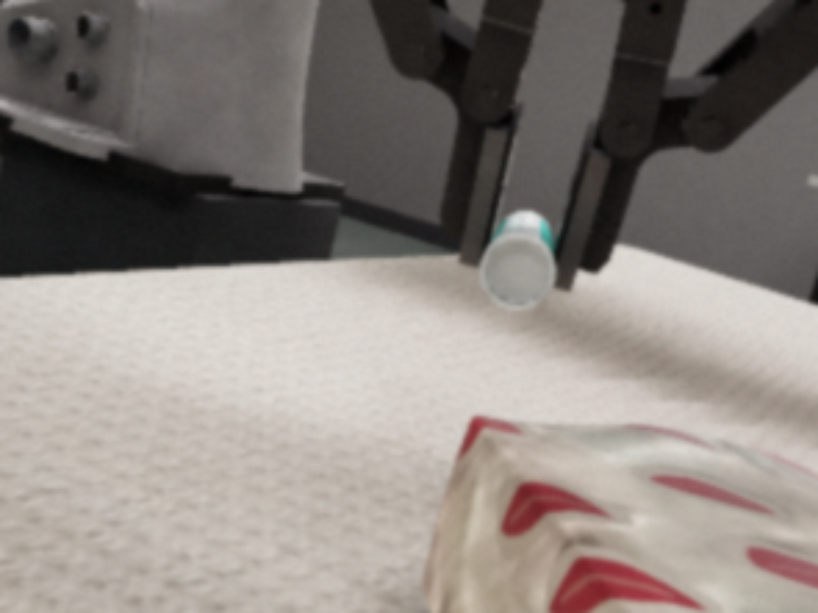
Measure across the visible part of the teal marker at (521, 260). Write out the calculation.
True span ≈ 1.6 cm
Endpoints: (483, 260), (554, 260)
Span in the image = 554 − 483 = 71 px
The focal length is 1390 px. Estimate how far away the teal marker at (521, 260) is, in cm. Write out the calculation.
Distance from the camera = focal length × true span ÷ span in the image = 1390 × 1.6 ÷ 71 = 31.3 cm
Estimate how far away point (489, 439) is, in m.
0.244
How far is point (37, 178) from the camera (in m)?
0.764
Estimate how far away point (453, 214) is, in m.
0.335
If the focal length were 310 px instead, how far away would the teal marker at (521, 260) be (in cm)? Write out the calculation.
Distance from the camera = focal length × true span ÷ span in the image = 310 × 1.6 ÷ 71 = 7.0 cm
